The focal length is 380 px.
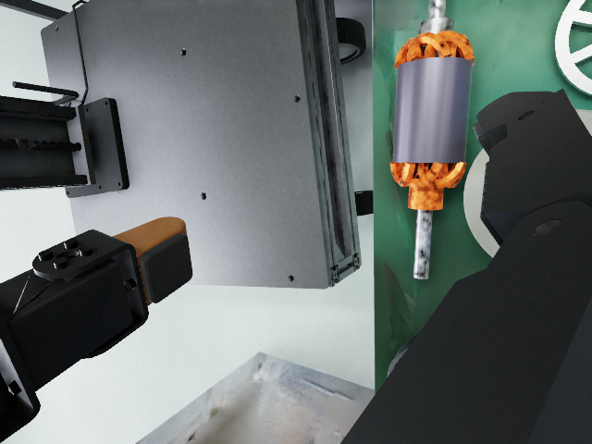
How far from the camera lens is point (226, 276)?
0.63m

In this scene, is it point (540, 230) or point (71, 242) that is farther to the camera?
point (71, 242)

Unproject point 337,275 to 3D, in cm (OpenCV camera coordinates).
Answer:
(6.1, 7.9, 57.1)

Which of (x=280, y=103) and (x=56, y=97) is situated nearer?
(x=280, y=103)

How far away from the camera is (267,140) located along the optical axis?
0.55 metres

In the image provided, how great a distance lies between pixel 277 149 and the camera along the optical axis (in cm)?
54.9

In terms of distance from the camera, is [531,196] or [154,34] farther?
[154,34]

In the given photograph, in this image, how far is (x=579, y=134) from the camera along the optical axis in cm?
7.0

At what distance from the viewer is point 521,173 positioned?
7.3 cm

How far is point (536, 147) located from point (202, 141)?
58.7 cm

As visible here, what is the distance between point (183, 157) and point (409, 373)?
0.64 metres

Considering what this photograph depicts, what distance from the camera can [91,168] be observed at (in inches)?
27.23

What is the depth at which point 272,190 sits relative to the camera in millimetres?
562

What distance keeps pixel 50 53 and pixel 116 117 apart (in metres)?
0.25

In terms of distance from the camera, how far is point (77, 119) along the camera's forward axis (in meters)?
0.68

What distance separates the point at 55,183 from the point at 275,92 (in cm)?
40.7

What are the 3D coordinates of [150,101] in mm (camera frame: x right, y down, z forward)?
(-252, -209, 663)

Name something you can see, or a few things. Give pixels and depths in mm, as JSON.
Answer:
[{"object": "rotor", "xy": [439, 105], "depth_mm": 224}, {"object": "white spoked disc", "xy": [573, 7], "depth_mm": 216}]
